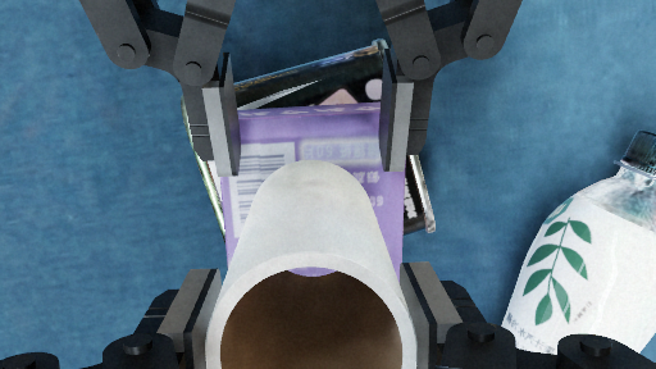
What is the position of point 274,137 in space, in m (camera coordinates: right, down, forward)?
(-0.019, -0.017, 0.228)

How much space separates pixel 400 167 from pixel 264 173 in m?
0.05

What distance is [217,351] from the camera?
0.13 metres

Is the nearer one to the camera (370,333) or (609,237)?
(370,333)

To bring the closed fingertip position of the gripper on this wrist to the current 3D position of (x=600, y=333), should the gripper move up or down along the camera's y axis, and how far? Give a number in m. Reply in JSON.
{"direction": "down", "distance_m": 0.036}

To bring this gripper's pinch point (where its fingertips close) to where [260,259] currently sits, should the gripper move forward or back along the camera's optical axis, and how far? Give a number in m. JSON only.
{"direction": "back", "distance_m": 0.023}

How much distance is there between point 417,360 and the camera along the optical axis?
0.439ft

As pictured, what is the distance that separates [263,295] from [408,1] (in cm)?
9.7

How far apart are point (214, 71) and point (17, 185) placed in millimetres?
188

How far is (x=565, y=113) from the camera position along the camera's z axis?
32.4cm

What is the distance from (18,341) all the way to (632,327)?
314mm

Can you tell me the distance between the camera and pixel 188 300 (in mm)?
132

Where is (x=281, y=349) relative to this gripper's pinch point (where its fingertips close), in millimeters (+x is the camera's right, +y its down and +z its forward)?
(-9, 15, 20)

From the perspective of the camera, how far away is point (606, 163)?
1.085 feet

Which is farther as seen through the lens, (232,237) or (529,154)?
(529,154)

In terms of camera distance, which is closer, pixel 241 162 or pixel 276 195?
pixel 276 195

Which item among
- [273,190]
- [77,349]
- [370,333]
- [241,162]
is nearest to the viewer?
[370,333]

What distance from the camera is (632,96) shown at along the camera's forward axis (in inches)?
12.72

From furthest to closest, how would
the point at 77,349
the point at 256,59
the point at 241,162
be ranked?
the point at 77,349, the point at 256,59, the point at 241,162

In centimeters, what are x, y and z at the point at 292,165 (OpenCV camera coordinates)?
(-1.2, -0.6, 21.5)

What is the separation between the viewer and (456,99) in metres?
0.32

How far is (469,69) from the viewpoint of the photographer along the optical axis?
12.52 inches

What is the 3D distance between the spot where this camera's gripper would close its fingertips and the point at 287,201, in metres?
0.03

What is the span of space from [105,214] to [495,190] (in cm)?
20.6

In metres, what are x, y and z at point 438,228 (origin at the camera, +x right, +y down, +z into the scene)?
(0.059, 0.024, 0.336)

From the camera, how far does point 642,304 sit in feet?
0.91

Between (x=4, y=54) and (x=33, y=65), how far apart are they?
15mm
